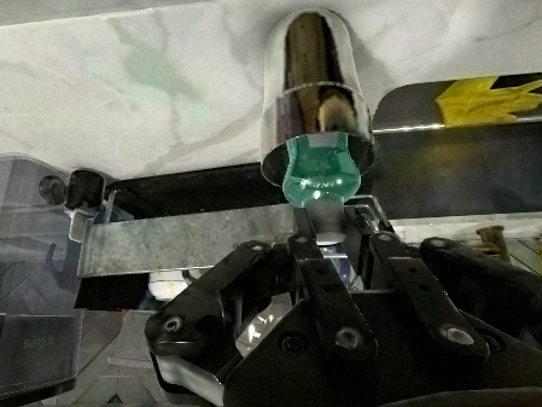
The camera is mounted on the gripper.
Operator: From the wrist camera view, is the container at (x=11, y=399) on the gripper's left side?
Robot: Yep
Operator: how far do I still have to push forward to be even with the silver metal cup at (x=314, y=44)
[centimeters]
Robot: ~4.7 cm
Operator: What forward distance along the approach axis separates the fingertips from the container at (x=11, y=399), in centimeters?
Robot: ~2.7 cm
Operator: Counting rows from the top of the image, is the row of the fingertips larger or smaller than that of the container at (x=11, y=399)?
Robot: Smaller
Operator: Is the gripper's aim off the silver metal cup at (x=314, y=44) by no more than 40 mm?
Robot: Nope
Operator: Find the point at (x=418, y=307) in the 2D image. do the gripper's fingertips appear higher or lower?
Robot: Higher
